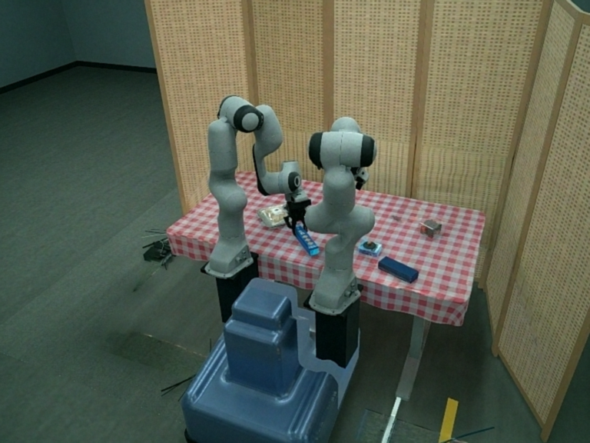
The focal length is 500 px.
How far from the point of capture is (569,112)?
1866 millimetres

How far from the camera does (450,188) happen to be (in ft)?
9.288

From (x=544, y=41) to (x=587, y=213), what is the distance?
2.999 feet

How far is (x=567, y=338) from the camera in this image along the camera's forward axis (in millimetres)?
1997

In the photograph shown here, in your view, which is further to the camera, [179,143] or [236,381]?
[179,143]

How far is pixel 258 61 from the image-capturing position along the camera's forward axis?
9.562 feet

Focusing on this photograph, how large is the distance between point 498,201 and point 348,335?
4.314 feet

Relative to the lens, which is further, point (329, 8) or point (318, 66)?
point (318, 66)

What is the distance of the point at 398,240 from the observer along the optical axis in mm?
2298

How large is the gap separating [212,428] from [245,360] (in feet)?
1.030

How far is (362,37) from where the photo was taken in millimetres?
2562

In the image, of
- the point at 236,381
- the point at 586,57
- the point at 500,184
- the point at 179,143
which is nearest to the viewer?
the point at 586,57

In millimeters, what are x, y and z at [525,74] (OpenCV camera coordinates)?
(1113, -706, 2399)

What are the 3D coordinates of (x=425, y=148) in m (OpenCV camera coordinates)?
(0.725, -0.402, 2.752)

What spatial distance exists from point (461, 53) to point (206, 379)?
6.354ft

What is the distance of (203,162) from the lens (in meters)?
3.290

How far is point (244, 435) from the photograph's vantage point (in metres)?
1.934
